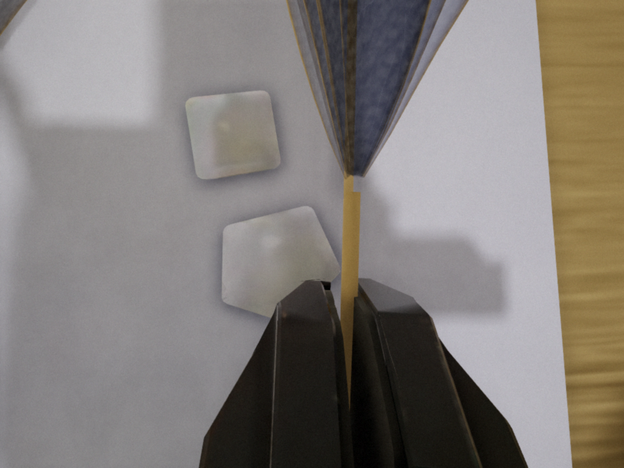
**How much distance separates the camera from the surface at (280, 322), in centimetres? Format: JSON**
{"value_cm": 7.6}

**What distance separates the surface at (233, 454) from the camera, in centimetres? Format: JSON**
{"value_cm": 6.4}

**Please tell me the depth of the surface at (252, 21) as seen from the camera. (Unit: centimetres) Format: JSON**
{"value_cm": 16.0}

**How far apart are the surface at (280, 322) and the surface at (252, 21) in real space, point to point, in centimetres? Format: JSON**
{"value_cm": 11.0}

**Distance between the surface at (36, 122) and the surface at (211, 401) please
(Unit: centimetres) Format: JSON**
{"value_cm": 8.6}

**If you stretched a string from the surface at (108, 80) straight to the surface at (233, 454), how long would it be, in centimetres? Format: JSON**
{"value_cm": 12.0}

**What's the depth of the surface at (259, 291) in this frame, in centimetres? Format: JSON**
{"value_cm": 14.9}

